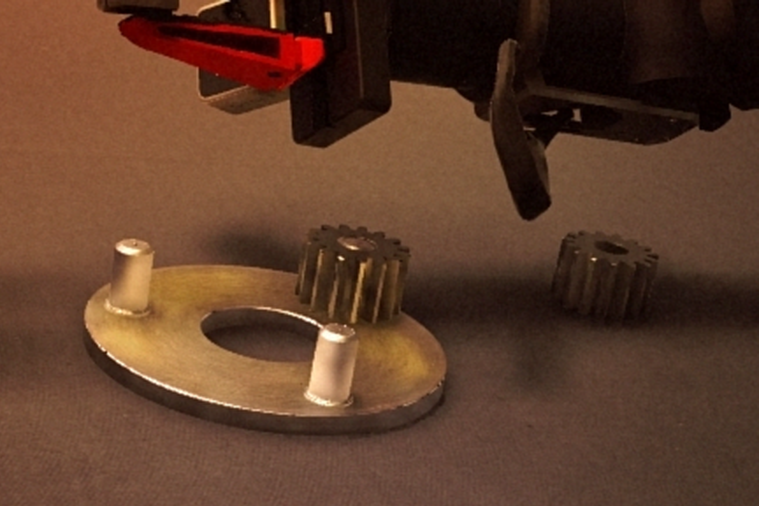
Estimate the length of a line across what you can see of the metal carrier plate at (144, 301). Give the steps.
Physical span: about 13.6 cm
Edges: (84, 311), (442, 388)
Apparent span = sqrt((442 - 84)^2 + (388 - 311)^2) = 366 px
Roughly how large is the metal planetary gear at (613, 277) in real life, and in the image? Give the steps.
Physical span: about 4.2 cm
Edges: (557, 263), (651, 287)
Apparent span = sqrt((651 - 557)^2 + (287 - 263)^2) = 97 px
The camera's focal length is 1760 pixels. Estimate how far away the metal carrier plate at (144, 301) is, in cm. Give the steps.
Depth = focal length * physical span / apparent span = 1760 * 13.6 / 366 = 65.4 cm
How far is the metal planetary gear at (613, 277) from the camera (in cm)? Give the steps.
Depth = focal length * physical span / apparent span = 1760 * 4.2 / 97 = 76.2 cm
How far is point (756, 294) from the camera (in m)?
0.816
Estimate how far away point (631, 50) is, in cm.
71.4
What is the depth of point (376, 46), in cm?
64.2
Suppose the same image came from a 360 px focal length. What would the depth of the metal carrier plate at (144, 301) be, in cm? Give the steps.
Depth = focal length * physical span / apparent span = 360 * 13.6 / 366 = 13.4 cm
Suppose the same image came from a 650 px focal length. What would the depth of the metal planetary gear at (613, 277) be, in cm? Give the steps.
Depth = focal length * physical span / apparent span = 650 * 4.2 / 97 = 28.1 cm
